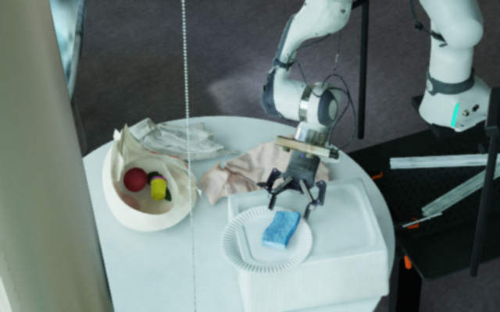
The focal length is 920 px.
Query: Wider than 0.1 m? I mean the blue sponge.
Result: nope
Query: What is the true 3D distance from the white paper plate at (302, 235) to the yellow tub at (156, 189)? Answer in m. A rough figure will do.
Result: 0.5
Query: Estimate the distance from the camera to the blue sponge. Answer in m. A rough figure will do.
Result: 2.3
